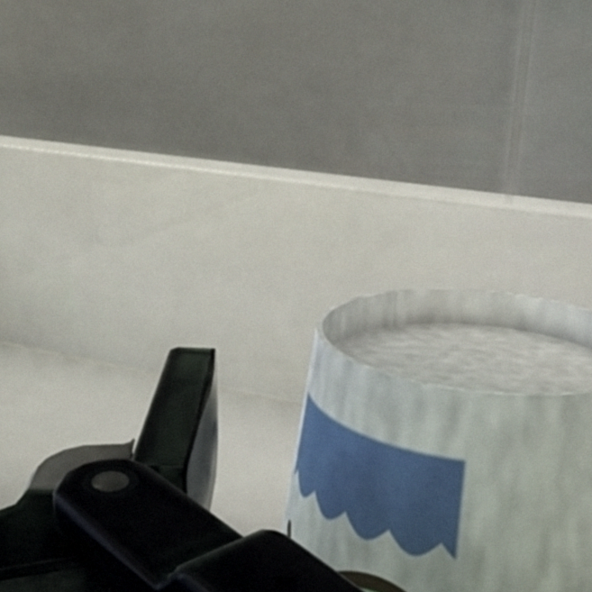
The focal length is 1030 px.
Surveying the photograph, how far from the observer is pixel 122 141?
495mm

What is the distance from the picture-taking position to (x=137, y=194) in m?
0.477

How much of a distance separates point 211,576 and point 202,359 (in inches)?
2.40

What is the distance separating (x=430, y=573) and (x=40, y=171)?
38.3 centimetres

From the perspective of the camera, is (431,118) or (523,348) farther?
(431,118)

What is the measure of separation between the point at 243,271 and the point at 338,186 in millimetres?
62

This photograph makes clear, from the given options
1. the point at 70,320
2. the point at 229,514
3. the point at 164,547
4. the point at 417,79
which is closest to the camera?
the point at 164,547

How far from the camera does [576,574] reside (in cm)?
15.7

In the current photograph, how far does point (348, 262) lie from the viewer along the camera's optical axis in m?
0.441

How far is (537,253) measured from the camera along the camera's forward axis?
40.5cm

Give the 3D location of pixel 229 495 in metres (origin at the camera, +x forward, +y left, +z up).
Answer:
(0.383, 0.025, -0.074)

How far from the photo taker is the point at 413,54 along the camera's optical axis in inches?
16.73

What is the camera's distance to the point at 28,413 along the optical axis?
0.450 m

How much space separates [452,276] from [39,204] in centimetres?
20.8

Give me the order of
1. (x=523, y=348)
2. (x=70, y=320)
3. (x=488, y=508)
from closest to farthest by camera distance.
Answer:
(x=488, y=508)
(x=523, y=348)
(x=70, y=320)

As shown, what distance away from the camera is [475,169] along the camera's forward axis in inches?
16.73

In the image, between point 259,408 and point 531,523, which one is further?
point 259,408

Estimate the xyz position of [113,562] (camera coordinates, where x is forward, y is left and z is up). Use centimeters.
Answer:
(9.9, 1.8, -2.6)

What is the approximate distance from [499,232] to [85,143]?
21.1 cm

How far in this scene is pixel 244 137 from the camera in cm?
46.7

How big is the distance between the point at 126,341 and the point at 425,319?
0.316m

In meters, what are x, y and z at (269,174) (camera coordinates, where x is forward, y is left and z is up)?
(0.451, 0.011, 0.053)
